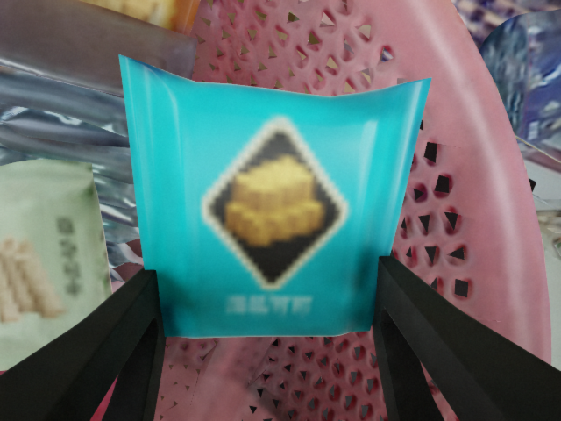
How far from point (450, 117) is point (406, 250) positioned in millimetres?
63

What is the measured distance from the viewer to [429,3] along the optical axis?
5.85 inches

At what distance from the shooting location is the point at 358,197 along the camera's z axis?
0.320ft

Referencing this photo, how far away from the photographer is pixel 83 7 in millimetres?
183

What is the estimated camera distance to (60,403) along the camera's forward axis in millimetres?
62

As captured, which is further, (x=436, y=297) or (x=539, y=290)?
(x=539, y=290)

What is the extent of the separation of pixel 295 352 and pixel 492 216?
143mm

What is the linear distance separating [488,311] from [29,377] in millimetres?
144

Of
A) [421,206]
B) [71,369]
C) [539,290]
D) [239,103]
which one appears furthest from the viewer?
[421,206]

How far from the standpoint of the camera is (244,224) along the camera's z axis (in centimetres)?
10.0

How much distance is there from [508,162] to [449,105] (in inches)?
1.07

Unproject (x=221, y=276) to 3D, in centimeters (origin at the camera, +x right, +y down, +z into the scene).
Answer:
(-1.3, 1.5, 10.4)

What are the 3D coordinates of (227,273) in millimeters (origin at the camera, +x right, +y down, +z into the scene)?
(-12, 14, 104)

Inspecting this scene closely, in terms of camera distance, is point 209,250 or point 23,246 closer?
point 209,250

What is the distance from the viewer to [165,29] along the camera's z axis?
0.629 ft

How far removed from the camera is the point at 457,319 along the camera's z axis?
0.258 ft

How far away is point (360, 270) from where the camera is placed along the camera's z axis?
10.6 centimetres
